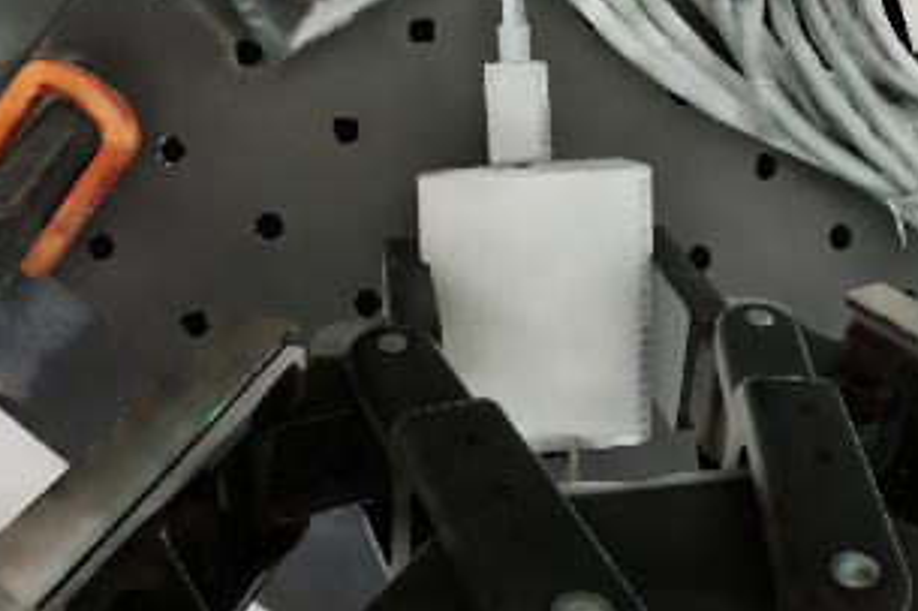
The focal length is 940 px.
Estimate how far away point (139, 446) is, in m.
0.095
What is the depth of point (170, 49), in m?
0.188
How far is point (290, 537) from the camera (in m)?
0.120
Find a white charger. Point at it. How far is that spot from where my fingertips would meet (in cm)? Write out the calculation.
Where the fingertips would meet: pixel (522, 276), depth ≈ 17.0 cm
White charger: pixel (567, 380), depth ≈ 15.2 cm
Ahead = object depth − fingertip depth = 15.2 − 17.0 = -1.8 cm
Right of the fingertips ≈ 0.4 cm
Down from the fingertips ≈ 1.6 cm
Total distance = √(ahead² + right² + down²) = √((-1.8)² + 0.4² + 1.6²) = 2.4 cm
